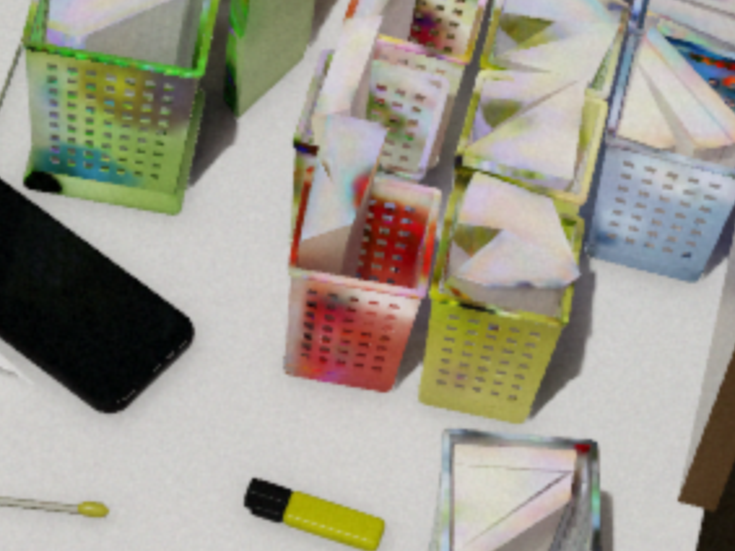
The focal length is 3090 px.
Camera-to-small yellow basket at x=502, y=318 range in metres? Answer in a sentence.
It's roughly 1.6 m from the lens.
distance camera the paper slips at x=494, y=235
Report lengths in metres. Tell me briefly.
1.6 m from the camera.
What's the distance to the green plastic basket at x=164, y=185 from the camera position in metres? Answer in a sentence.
It's roughly 1.7 m from the lens.
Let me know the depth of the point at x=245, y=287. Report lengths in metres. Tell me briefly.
Looks like 1.7 m.
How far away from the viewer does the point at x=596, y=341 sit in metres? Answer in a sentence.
The point at x=596, y=341 sits about 1.7 m away.
